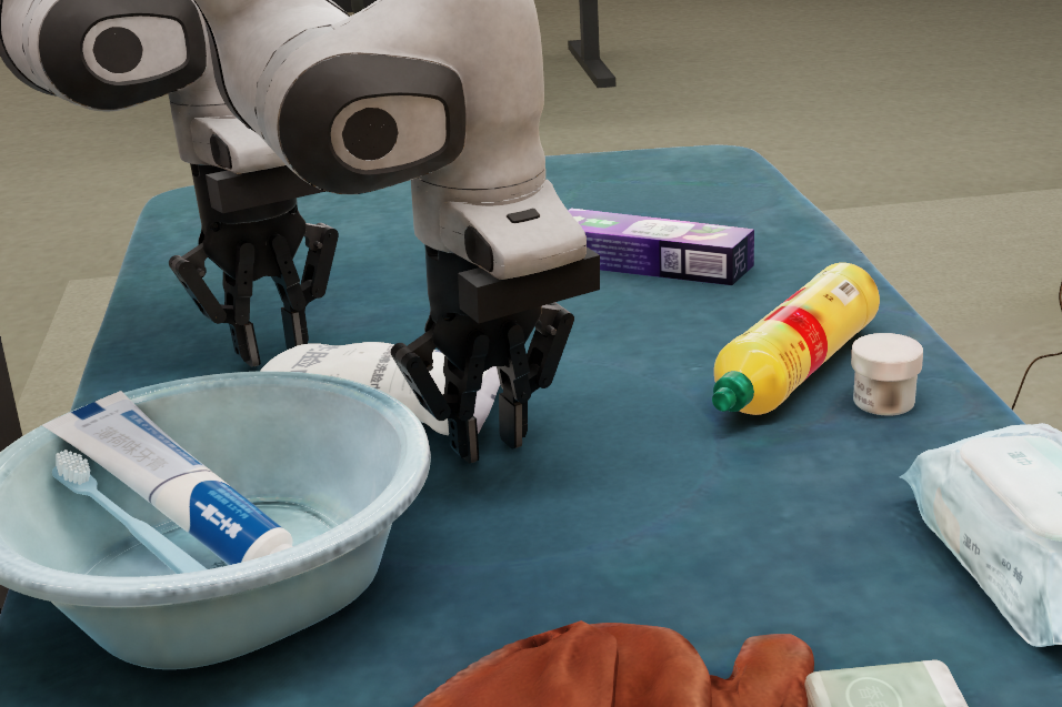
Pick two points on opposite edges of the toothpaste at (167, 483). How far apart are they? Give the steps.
Real size ≈ 4.1 cm
Edge pixels: (152, 504), (190, 453)
Size in the image = √((190 − 152)² + (504 − 453)²) = 64 px
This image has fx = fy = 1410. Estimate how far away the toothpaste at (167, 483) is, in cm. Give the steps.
Depth = focal length × real size ÷ size in the image = 1410 × 4.1 ÷ 64 = 90.3 cm
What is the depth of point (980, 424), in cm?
106.4
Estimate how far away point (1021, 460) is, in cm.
88.0
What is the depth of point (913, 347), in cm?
107.6
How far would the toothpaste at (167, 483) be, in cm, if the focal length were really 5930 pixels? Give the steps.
Depth = focal length × real size ÷ size in the image = 5930 × 4.1 ÷ 64 = 379.9 cm
